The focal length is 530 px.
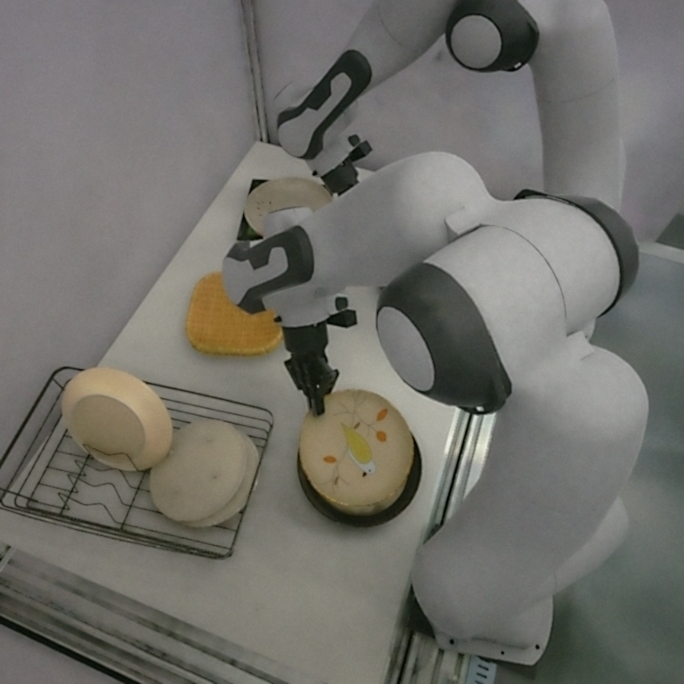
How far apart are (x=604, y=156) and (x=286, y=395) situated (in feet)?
2.230

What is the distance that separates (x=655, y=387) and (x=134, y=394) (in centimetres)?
99.3

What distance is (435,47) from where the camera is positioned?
3.642ft

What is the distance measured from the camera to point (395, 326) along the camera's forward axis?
14.44 inches

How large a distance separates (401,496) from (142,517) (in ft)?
1.478

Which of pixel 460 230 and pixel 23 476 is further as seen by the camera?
pixel 23 476

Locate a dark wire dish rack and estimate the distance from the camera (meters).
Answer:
(36, 509), 0.896 meters

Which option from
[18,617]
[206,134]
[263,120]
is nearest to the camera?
[18,617]

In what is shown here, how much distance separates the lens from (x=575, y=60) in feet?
2.273

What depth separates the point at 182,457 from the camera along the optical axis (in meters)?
0.914

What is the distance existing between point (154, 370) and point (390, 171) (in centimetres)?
78.0

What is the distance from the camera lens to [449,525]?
55.6 centimetres

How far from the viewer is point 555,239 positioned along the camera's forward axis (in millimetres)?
375

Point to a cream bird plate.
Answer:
(346, 456)

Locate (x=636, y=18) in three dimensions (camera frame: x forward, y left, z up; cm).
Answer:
(94.4, -52.3, 57.5)

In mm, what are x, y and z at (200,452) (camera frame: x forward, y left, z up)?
(910, 242, -190)

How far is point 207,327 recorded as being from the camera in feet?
3.597

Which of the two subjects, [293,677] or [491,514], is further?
[293,677]

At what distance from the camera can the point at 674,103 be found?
3.395ft
